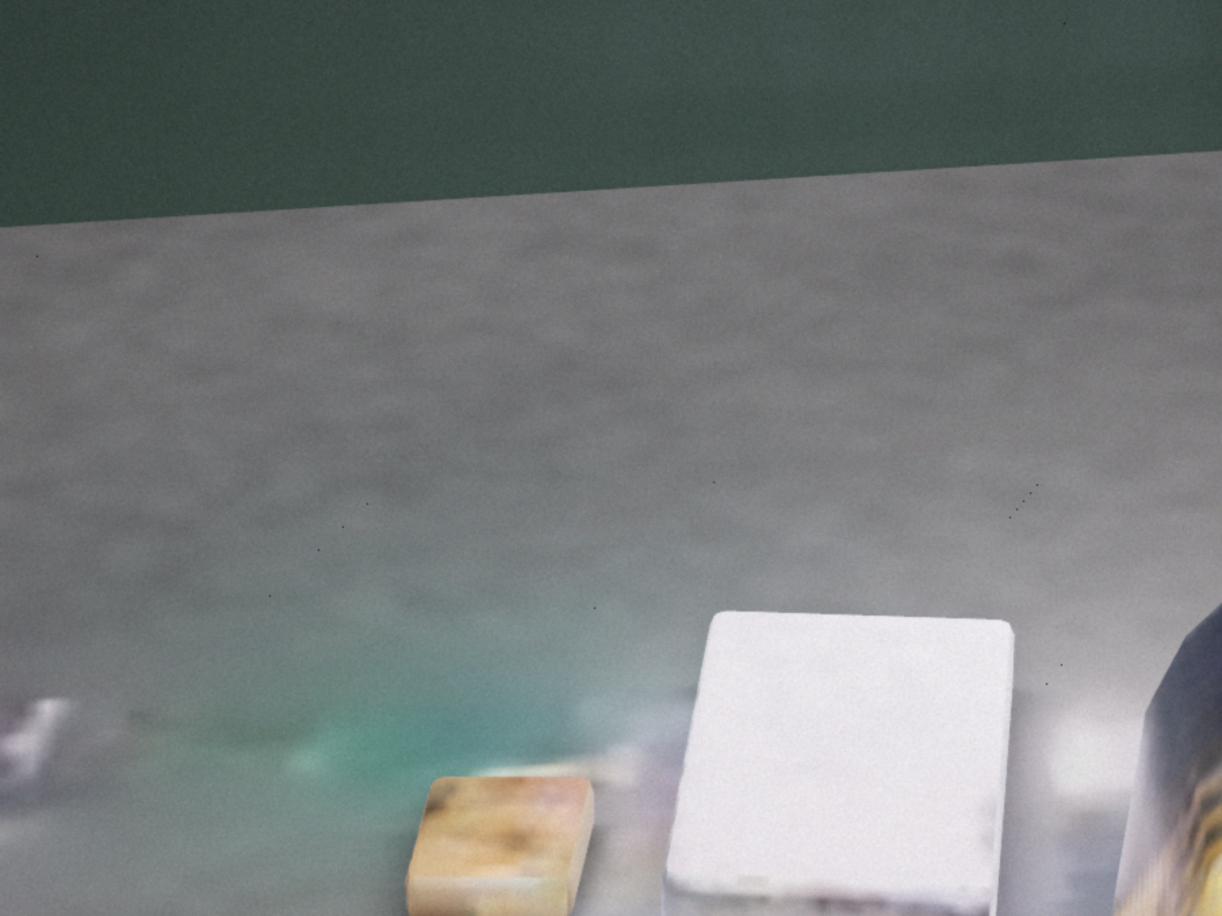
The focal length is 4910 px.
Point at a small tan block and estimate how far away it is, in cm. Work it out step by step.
Position in the image: (547, 824)
Endpoints: (413, 850), (586, 850)
Span in pixels = 586 - 413 = 173 px
Actual span: about 2.3 cm
Depth = focal length * actual span / span in pixels = 4910 * 2.3 / 173 = 65.3 cm
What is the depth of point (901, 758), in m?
0.635
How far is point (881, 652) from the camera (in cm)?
65.6
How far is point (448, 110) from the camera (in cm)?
82.5
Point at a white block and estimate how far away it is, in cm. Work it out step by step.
Position in the image: (851, 782)
Endpoints: (680, 772), (1005, 787)
Span in pixels = sqrt((1005 - 680)^2 + (787 - 772)^2) = 325 px
Actual span: about 4.2 cm
Depth = focal length * actual span / span in pixels = 4910 * 4.2 / 325 = 63.5 cm
